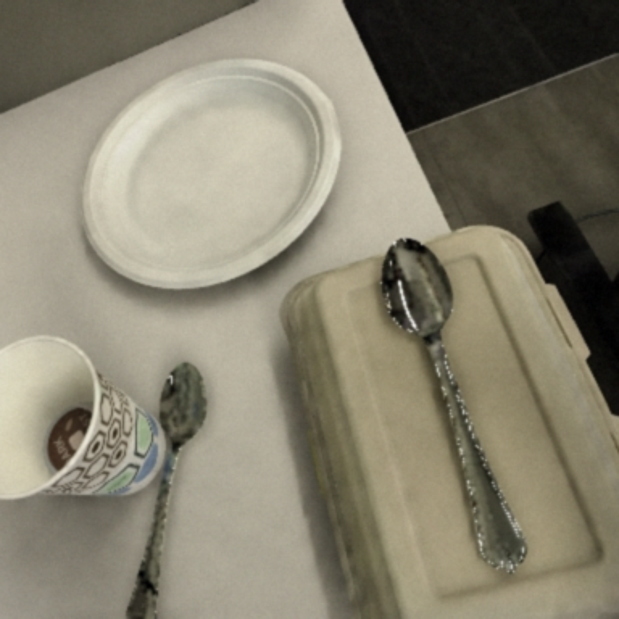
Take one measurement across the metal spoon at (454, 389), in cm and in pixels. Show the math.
Physical span ≈ 17.0 cm
Endpoints: (397, 240), (520, 562)
Apparent span = √((520 - 397)² + (562 - 240)²) = 345 px
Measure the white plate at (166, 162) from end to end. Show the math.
Physical span ≈ 22.3 cm
Endpoints: (114, 269), (305, 77)
Apparent span = √((305 - 114)² + (269 - 77)²) = 271 px
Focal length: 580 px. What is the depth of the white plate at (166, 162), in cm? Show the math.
Distance from the camera = focal length · physical span / apparent span = 580 · 22.3 / 271 = 47.7 cm
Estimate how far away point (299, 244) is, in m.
0.444
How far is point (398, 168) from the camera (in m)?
0.448
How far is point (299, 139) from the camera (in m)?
0.482
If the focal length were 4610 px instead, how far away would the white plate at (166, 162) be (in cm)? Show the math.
Distance from the camera = focal length · physical span / apparent span = 4610 · 22.3 / 271 = 379.3 cm
